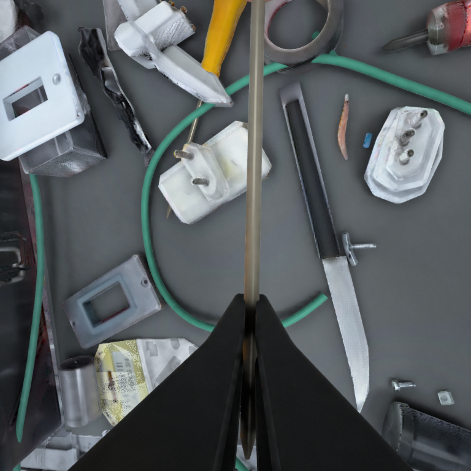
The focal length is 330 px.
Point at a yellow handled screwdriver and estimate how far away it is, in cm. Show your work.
Pixel: (224, 19)
Edges: (208, 30), (232, 39)
Apparent span = √((232 - 208)² + (39 - 30)²) = 26 px
True span ≈ 1.7 cm
Depth = focal length × true span / apparent span = 330 × 1.7 / 26 = 21.6 cm
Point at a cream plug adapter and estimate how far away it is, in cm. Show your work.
Pixel: (216, 161)
Edges: (195, 143), (230, 200)
Apparent span = √((230 - 195)² + (200 - 143)²) = 67 px
True span ≈ 4.5 cm
Depth = focal length × true span / apparent span = 330 × 4.5 / 67 = 22.2 cm
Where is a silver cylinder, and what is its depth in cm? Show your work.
Pixel: (80, 409)
Edges: (75, 356), (84, 425)
Apparent span = √((84 - 75)² + (425 - 356)²) = 70 px
True span ≈ 5.5 cm
Depth = focal length × true span / apparent span = 330 × 5.5 / 70 = 25.9 cm
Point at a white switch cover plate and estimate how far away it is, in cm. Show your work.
Pixel: (22, 136)
Edges: (14, 52), (44, 142)
Apparent span = √((44 - 14)² + (142 - 52)²) = 95 px
True span ≈ 6.6 cm
Depth = focal length × true span / apparent span = 330 × 6.6 / 95 = 22.9 cm
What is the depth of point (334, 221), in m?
0.22
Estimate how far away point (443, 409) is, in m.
0.21
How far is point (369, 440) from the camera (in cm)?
4.8
